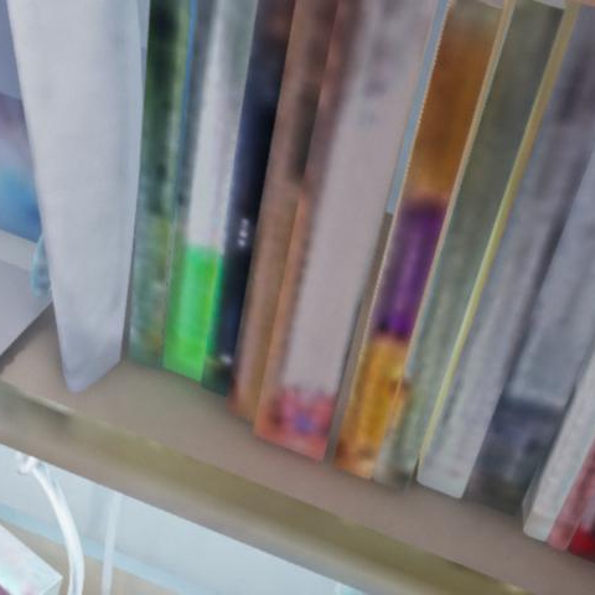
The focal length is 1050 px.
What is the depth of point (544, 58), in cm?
37.6
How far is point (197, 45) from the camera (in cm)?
43.4
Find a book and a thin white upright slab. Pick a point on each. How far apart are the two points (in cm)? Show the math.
Book: pixel (312, 331), depth ≈ 45.2 cm
Thin white upright slab: pixel (76, 78), depth ≈ 44.0 cm
Difference in the image plane ≈ 14.6 cm
Depth difference = 45.2 - 44.0 = 1.2 cm
Straight-line distance = √(difference in the image plane² + depth difference²) = √(14.6² + 1.2²) = 14.6 cm
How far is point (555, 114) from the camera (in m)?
0.393
